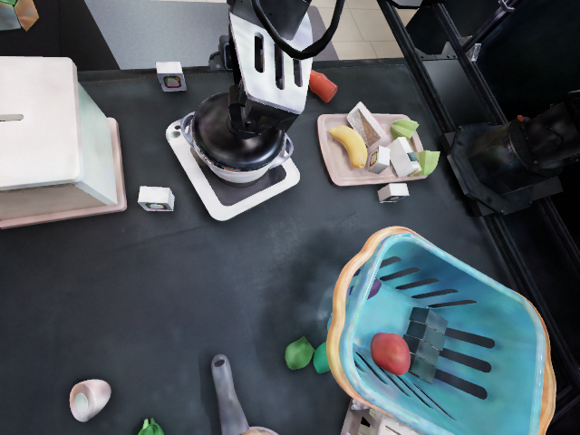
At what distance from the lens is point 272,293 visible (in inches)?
13.70

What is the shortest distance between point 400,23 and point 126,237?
2.470 feet

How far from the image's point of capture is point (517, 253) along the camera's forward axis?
456 mm

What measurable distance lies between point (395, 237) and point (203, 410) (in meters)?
0.319

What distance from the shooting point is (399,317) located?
38.1cm

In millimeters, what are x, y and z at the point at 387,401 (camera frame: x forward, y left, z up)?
(221, -93, -175)

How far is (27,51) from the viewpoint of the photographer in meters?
0.614

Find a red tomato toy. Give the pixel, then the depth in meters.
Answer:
(393,352), 0.316 meters

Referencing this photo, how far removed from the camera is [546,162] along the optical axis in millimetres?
395

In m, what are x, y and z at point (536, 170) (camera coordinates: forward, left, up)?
(0.399, -0.424, 0.080)

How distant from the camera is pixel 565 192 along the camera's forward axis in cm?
51.9

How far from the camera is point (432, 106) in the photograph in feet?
1.751

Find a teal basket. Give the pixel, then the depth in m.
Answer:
(352, 319), 0.236 m

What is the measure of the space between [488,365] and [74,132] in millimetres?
676

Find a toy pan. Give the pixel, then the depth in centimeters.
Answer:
(231, 409), 26.3 centimeters

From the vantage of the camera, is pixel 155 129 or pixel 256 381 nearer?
pixel 256 381

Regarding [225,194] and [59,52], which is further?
[59,52]

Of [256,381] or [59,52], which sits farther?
[59,52]

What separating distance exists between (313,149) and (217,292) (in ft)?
0.968

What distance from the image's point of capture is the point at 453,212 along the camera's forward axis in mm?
470
